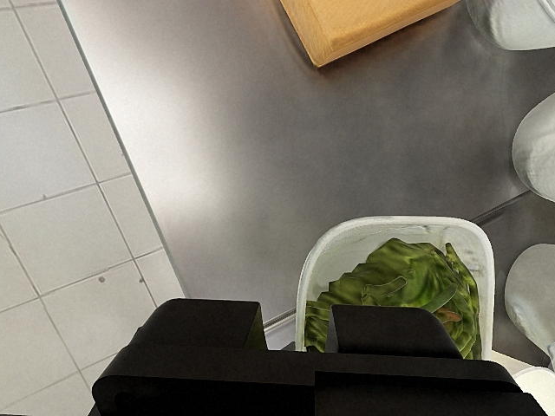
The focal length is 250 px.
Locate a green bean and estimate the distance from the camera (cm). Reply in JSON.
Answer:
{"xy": [443, 296], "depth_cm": 13.6}

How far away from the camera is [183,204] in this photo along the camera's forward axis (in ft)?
0.723

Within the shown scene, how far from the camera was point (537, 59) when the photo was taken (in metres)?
0.314

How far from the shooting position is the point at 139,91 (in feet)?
0.687

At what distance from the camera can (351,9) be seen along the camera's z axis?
0.206 meters

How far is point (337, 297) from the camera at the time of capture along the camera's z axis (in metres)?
0.150

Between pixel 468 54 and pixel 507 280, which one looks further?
pixel 507 280

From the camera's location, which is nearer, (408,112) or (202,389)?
(202,389)

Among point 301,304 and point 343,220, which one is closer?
point 301,304

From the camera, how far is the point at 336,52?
0.212 meters

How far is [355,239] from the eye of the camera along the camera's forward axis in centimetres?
16.0

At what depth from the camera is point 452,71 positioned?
0.922ft

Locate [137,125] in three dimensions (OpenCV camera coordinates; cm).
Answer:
(-10.9, -6.5, 21.0)

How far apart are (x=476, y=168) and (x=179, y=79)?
1.114 feet

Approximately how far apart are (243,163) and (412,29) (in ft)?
0.780

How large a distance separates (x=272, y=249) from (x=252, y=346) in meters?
0.194

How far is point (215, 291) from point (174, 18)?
22.9cm

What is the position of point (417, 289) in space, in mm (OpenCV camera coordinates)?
(80, 47, 139)
